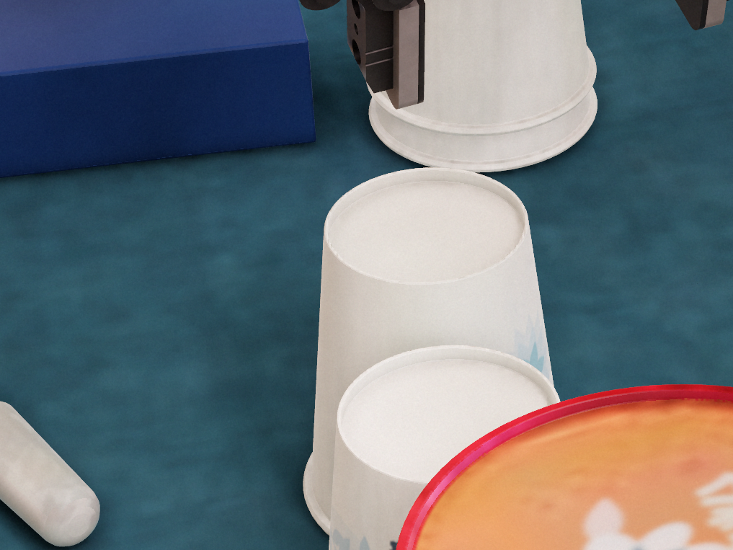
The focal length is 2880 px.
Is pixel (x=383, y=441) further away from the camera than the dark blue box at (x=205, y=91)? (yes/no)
No.
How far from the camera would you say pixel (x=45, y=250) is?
0.896m.
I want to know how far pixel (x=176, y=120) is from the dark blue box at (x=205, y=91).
0.014m.
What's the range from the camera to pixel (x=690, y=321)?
0.847m.
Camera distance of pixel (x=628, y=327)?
0.846m.
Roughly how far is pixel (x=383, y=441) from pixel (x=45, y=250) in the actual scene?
0.246m.
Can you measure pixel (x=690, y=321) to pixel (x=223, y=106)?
0.175m.
